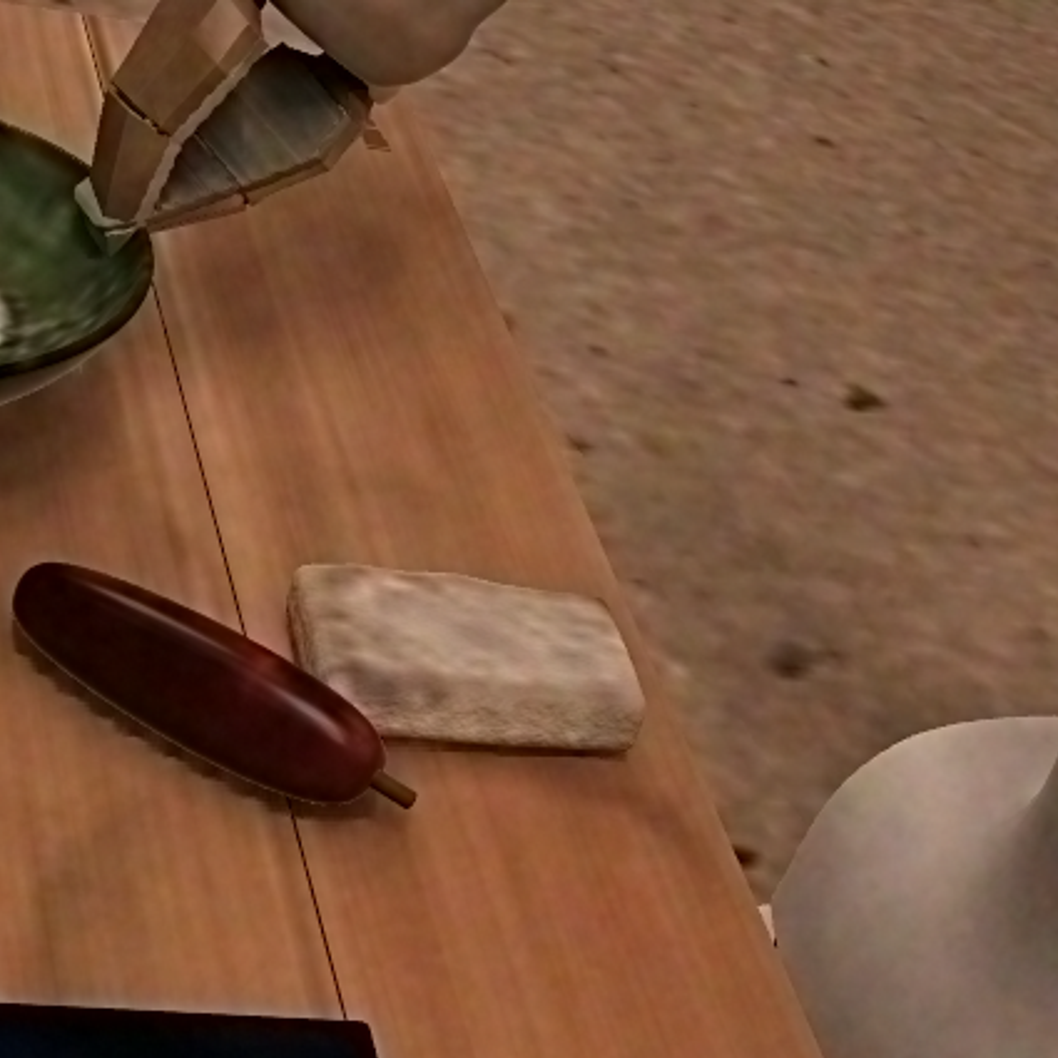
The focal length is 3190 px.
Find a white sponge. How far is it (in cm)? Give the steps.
Location: (374, 631)
Endpoints: (296, 644), (634, 673)
Span in the image = √((634 − 296)² + (673 − 644)²) = 339 px
Physical span ≈ 10.9 cm
Depth = focal length × physical span / span in the image = 3190 × 10.9 / 339 = 102.6 cm
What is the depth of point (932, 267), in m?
2.495
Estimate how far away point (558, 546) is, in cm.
112.2
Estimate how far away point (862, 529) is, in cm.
212.2
